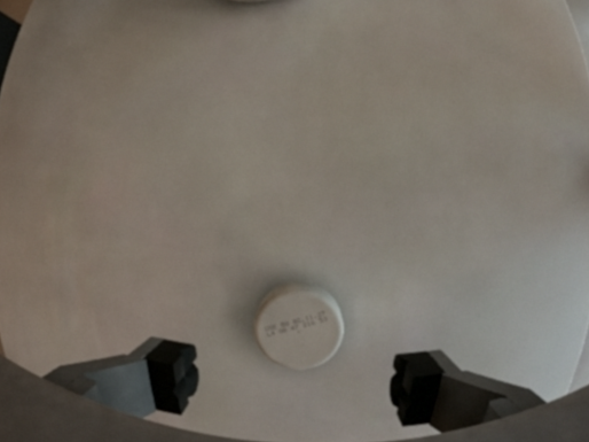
gripper aperture needed for the white bottle cap near (312, 335)? Use m.
=> 0.037
What's the depth of the white bottle cap near (312, 335) in this frame? Use m.
=> 0.116
